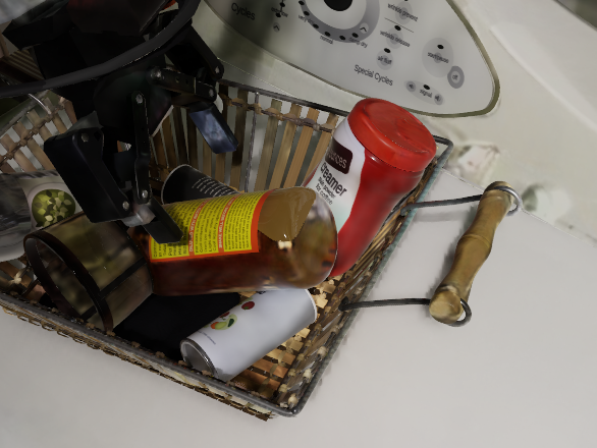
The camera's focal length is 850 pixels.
Operator: Depth to the spot at <414, 437>, please. (in inches) A rough figure will do. Format: JSON
Robot: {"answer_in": 22}
Operator: Say the depth of the slatted basket at <467, 264>. (in inches) A rough figure will do. Format: JSON
Robot: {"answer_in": 19}
Operator: i need the depth for the spot at <46, 351>
(in inches) A rough figure will do. Format: JSON
Robot: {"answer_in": 25}
Operator: I'd like the distance from the camera to the spot at <311, 179>. (in inches) A rough figure will do. Format: JSON
Robot: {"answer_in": 24}
Operator: What distance separates the spot at <328, 76> from the camera in inches? A rough figure will do. Format: JSON
Robot: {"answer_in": 31}
Operator: Is the spot at <247, 213> or is the spot at <397, 290> the farther one from the camera? Format: JSON
Robot: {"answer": "spot at <397, 290>"}
Operator: Along the viewing direction, how far away is the spot at <290, 300> in inches? A rough figure will do. Format: JSON
Robot: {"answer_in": 23}
